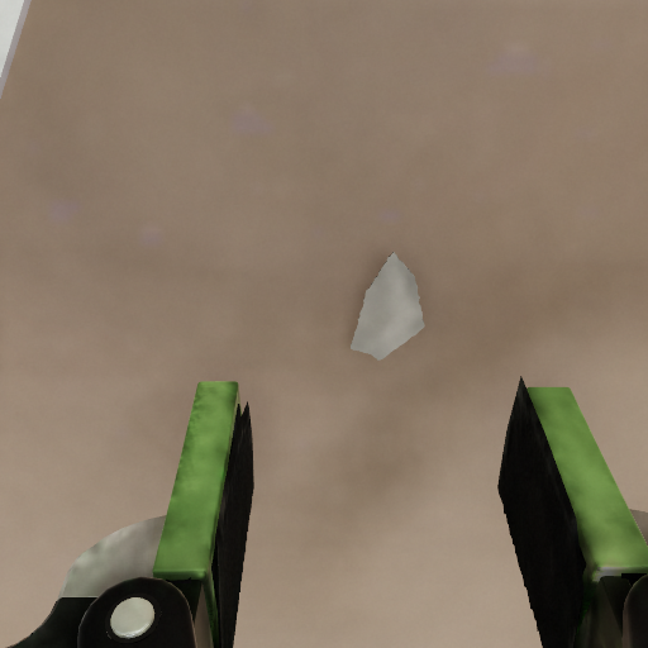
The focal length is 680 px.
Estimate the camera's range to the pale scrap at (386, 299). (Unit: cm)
13.1
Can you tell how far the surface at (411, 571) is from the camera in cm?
18.2
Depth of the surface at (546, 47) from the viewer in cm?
10.6
